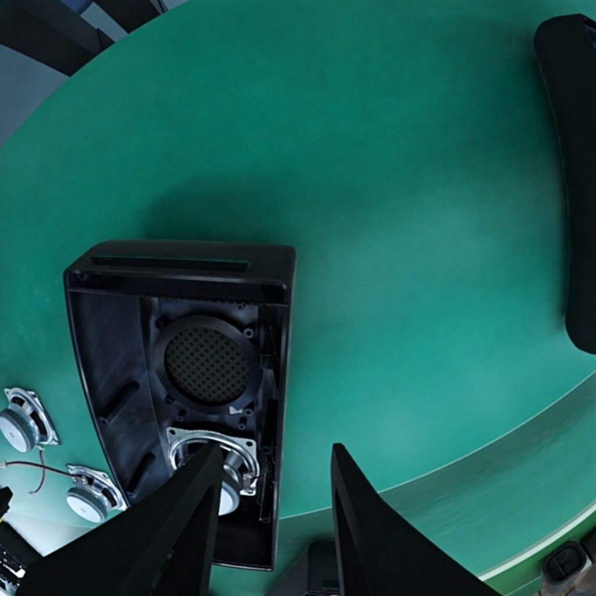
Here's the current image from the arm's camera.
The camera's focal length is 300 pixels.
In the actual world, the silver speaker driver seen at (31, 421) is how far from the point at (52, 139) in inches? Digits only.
9.4

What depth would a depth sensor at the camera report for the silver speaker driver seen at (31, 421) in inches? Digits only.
7.2

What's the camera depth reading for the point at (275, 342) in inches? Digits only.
5.3

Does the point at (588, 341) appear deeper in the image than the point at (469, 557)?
no

